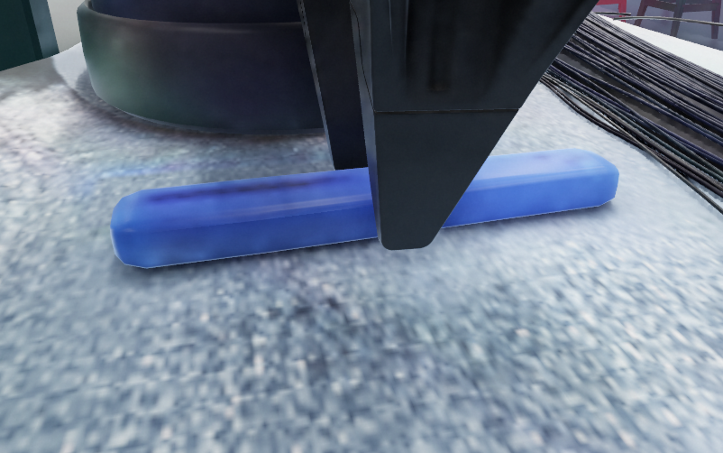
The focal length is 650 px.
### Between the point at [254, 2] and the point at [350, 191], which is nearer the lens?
point at [350, 191]

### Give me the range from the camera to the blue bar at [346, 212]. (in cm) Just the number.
14.9

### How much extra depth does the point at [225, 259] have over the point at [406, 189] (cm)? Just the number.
2.1

